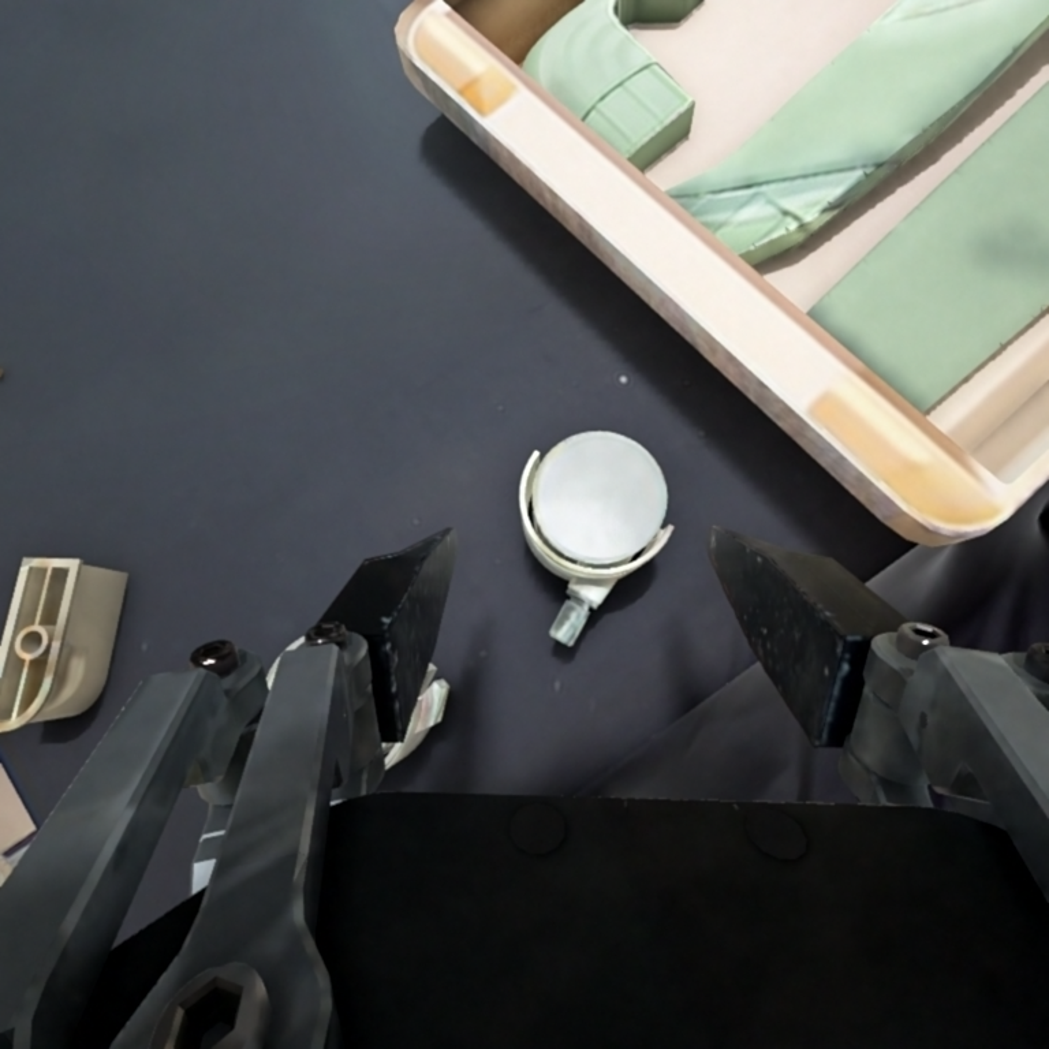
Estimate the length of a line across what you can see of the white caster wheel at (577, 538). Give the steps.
Actual size: about 4.3 cm
Edges: (532, 550), (663, 517)
Size in the image = sqrt((663 - 532)^2 + (550 - 517)^2) = 135 px
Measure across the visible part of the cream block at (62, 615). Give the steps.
Actual size: about 5.5 cm
Edges: (41, 721), (75, 558)
Size in the image = sqrt((75 - 41)^2 + (721 - 558)^2) = 167 px
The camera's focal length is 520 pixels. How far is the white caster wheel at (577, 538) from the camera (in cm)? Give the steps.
Distance = focal length * actual size / size in the image = 520 * 4.3 / 135 = 16.6 cm
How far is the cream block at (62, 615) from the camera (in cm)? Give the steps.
Distance = focal length * actual size / size in the image = 520 * 5.5 / 167 = 17.1 cm
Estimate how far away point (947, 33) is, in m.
0.20
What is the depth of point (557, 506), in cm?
16.0
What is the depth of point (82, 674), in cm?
18.2
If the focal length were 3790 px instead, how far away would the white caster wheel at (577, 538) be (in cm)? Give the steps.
Distance = focal length * actual size / size in the image = 3790 * 4.3 / 135 = 120.7 cm
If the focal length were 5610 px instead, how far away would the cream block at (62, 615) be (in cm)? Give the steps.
Distance = focal length * actual size / size in the image = 5610 * 5.5 / 167 = 184.8 cm
